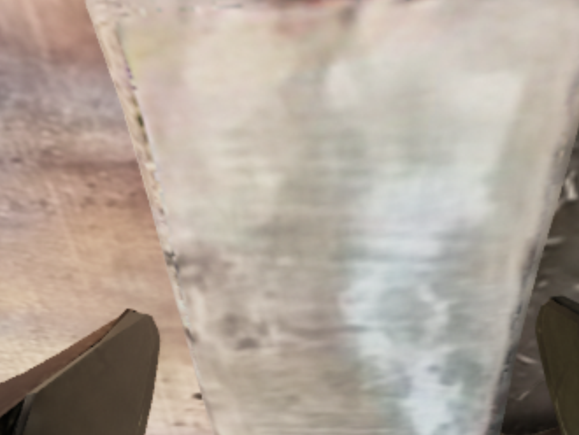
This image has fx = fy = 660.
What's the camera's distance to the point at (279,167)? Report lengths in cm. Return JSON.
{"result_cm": 9}
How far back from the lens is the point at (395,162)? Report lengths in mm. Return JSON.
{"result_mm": 87}
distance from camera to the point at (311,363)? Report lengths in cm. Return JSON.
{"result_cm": 12}
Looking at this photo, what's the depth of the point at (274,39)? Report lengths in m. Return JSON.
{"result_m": 0.08}
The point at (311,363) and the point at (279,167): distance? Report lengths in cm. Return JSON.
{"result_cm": 5}
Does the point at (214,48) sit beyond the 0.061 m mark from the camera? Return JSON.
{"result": true}
